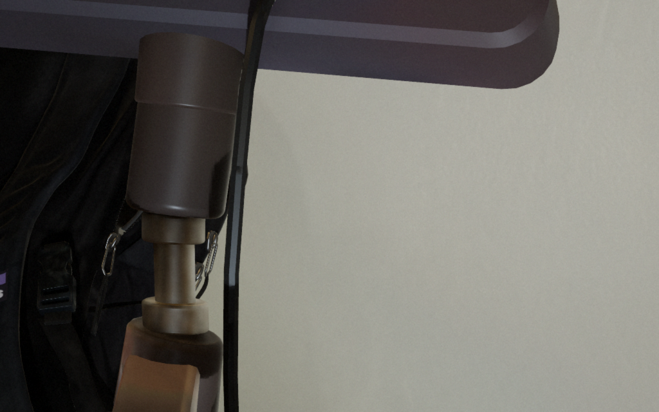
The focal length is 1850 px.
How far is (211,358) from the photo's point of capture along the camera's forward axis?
486 mm

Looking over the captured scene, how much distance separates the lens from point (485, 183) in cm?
122.1

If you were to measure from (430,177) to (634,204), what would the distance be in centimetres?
16.2

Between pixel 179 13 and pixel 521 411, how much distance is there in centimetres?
79.9

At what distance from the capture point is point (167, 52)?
0.48 metres

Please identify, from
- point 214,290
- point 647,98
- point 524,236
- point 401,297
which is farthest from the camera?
point 214,290

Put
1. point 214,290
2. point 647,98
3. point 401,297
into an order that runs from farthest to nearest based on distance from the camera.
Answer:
point 214,290, point 401,297, point 647,98

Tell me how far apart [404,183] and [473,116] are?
78mm

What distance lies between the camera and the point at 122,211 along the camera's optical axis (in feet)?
4.50

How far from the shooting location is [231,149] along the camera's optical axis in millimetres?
488

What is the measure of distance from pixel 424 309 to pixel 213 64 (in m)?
0.81

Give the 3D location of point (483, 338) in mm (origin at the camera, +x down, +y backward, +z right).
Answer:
(89, -1240, 103)

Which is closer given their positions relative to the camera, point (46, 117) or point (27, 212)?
point (27, 212)

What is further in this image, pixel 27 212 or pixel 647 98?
pixel 27 212

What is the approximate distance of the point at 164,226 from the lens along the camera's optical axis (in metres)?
0.48

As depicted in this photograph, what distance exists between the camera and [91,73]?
50.87 inches

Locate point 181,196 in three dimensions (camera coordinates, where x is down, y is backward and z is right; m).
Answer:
(-0.002, -0.478, -0.038)

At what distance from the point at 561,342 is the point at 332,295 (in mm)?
198

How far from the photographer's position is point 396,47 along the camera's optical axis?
46.2 cm

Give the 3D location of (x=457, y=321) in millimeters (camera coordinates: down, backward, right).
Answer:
(78, -1253, 87)

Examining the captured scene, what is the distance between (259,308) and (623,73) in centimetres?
37.1

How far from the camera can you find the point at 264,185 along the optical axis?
4.457 feet

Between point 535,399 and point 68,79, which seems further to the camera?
point 68,79
